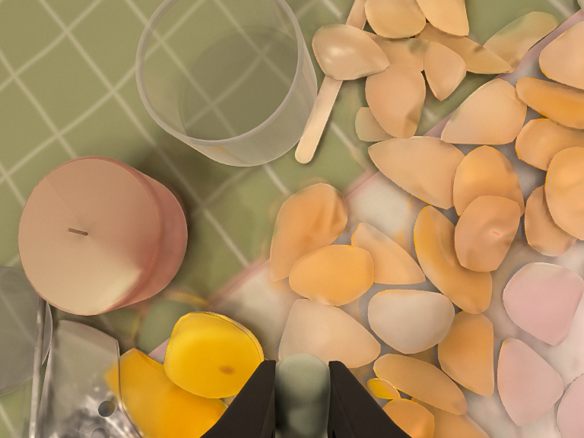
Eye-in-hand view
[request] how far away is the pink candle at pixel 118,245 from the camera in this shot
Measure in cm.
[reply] ~21.9 cm
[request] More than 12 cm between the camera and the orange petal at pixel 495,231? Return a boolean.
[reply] True
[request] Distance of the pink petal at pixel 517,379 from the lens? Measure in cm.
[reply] ~21.8 cm
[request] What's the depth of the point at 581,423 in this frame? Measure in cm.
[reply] ~21.1 cm
